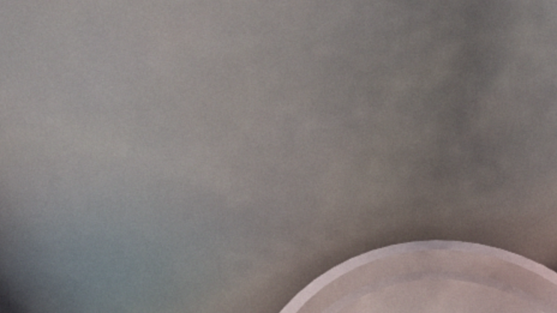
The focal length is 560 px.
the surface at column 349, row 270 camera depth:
81 mm
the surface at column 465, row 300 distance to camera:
84 mm
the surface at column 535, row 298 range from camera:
77 mm
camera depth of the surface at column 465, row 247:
80 mm
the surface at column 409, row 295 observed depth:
85 mm
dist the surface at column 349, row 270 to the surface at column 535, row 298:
28 mm
